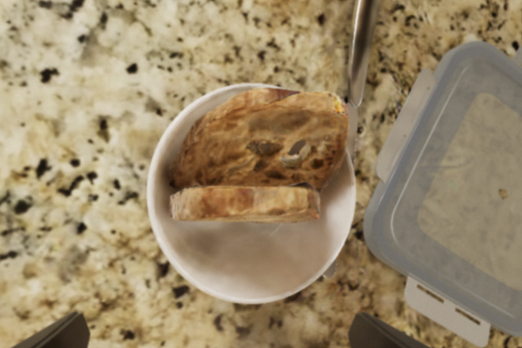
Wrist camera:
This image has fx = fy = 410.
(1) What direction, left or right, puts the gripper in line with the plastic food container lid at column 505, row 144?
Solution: Right
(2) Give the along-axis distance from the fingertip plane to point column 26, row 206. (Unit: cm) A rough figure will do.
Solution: 10 cm
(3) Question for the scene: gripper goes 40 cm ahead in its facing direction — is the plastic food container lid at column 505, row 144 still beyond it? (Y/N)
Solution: N
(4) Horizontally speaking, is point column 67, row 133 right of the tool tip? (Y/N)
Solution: N
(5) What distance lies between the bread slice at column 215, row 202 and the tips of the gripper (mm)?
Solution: 54 mm
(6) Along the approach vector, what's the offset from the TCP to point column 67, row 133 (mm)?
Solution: 134 mm
